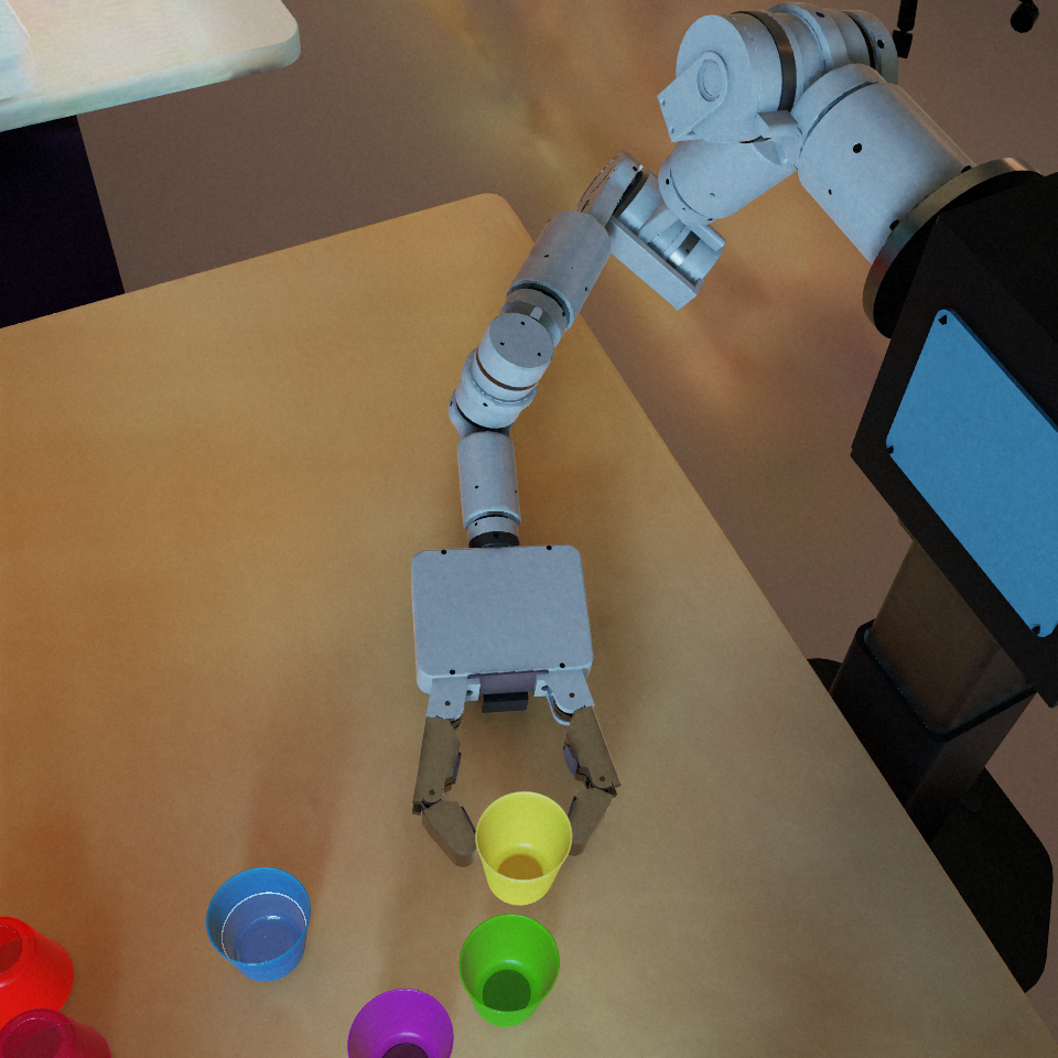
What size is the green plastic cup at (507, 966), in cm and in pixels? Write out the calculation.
Real size: about 8.1 cm
Edge pixels: (472, 1002), (546, 928)
Apparent size = sqrt((546 - 472)^2 + (1002 - 928)^2) = 105 px
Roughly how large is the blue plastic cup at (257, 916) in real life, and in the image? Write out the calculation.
Real size: about 8.7 cm
Edge pixels: (247, 977), (266, 867)
Apparent size = sqrt((266 - 247)^2 + (977 - 867)^2) = 112 px
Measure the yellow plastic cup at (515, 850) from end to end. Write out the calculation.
Real size: about 9.5 cm
Edge pixels: (492, 892), (546, 795)
Apparent size = sqrt((546 - 492)^2 + (892 - 795)^2) = 111 px
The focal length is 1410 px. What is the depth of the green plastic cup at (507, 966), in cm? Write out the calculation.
Distance = focal length * real size / apparent size = 1410 * 8.1 / 105 = 108.8 cm
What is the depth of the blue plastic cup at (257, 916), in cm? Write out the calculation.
Distance = focal length * real size / apparent size = 1410 * 8.7 / 112 = 109.5 cm
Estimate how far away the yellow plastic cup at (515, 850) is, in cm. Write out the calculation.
Distance = focal length * real size / apparent size = 1410 * 9.5 / 111 = 120.7 cm
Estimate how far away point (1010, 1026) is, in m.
1.223
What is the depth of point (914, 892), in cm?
128.0
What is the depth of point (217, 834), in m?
1.218
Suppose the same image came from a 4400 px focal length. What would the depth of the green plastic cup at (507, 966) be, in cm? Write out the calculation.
Distance = focal length * real size / apparent size = 4400 * 8.1 / 105 = 339.4 cm
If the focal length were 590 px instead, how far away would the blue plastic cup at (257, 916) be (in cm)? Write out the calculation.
Distance = focal length * real size / apparent size = 590 * 8.7 / 112 = 45.8 cm
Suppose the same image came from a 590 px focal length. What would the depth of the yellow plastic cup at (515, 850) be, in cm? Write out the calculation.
Distance = focal length * real size / apparent size = 590 * 9.5 / 111 = 50.5 cm
